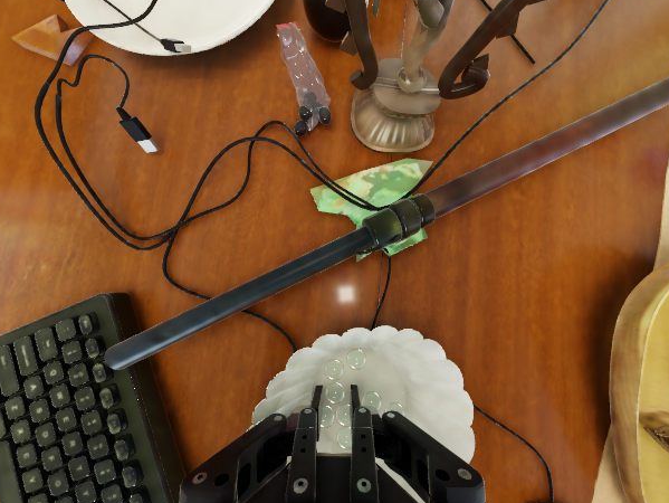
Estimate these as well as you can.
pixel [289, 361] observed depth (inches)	5.6
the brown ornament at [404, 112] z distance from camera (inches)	6.9
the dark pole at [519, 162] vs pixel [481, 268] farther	pixel [481, 268]
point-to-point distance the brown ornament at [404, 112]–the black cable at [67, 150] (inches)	11.7
